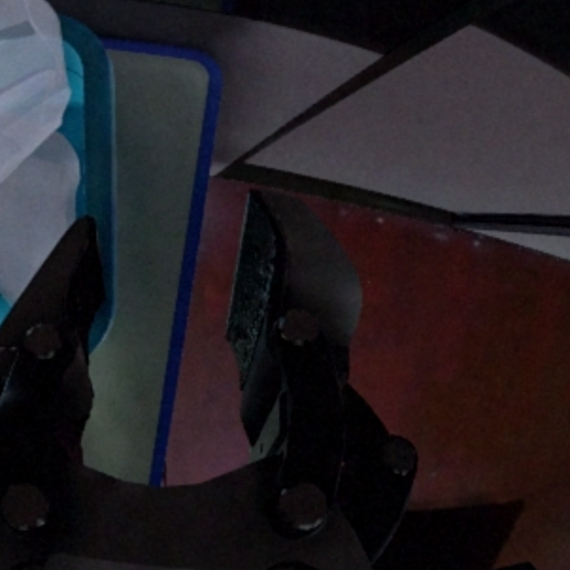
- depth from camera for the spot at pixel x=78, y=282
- about 97 millimetres
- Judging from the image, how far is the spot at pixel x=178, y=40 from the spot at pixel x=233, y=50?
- about 33 millimetres
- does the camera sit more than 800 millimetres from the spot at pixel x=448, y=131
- no
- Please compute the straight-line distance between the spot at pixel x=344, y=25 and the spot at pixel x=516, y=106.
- about 232 millimetres
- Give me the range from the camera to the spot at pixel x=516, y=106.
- about 349 millimetres
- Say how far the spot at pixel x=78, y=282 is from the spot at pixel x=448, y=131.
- about 473 millimetres
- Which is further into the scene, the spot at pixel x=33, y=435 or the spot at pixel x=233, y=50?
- the spot at pixel x=233, y=50
